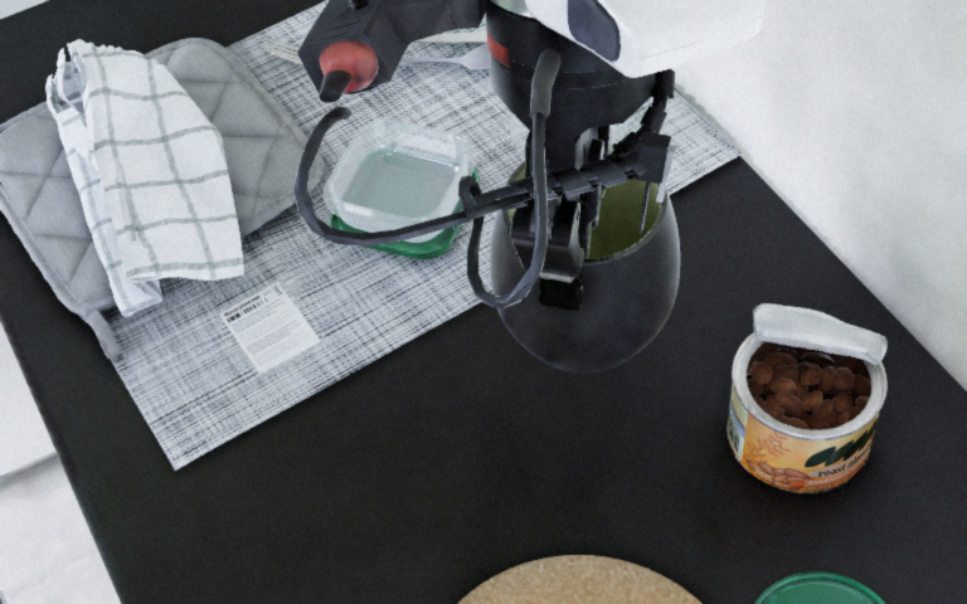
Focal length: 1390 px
### Checking: how far is the opened food can from my camera right now?
78.9 cm.

### Grasp planning: width of the white checked towel?
10.8 cm.

### Width of the opened food can please.
8.2 cm.

